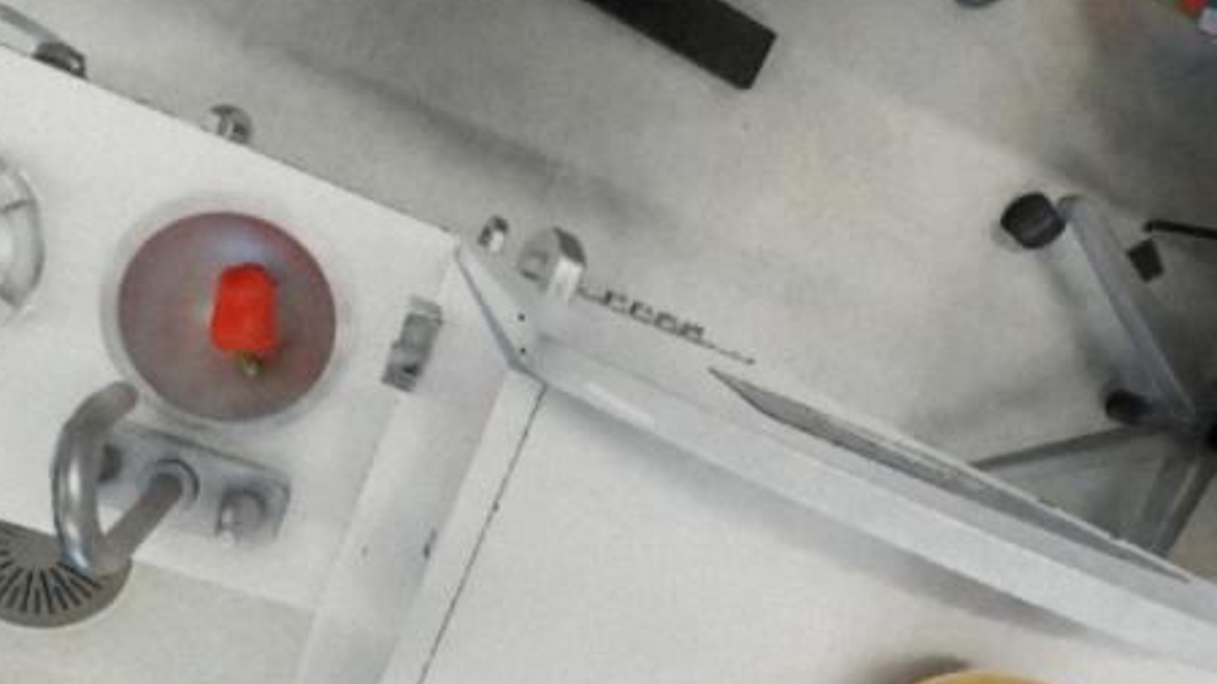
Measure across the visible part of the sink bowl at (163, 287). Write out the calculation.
True size ~ 16.5 cm
Edge pixels: (100, 313), (354, 313)
Apparent size = 354 - 100 = 254 px
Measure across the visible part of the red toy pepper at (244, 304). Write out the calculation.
True size ~ 7.6 cm
Edge pixels: (244, 262), (244, 367)
Apparent size = 367 - 262 = 105 px
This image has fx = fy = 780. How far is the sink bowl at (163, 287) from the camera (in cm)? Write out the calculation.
Depth = focal length * true size / apparent size = 780 * 16.5 / 254 = 50.7 cm
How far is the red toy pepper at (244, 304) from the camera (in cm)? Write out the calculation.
Depth = focal length * true size / apparent size = 780 * 7.6 / 105 = 56.5 cm
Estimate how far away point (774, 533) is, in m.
0.192
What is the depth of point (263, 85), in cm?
90.4
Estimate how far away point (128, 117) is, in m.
0.493
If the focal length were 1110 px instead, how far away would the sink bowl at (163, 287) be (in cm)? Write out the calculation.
Depth = focal length * true size / apparent size = 1110 * 16.5 / 254 = 72.1 cm
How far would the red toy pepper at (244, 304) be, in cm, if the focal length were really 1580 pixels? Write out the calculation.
Depth = focal length * true size / apparent size = 1580 * 7.6 / 105 = 114.4 cm
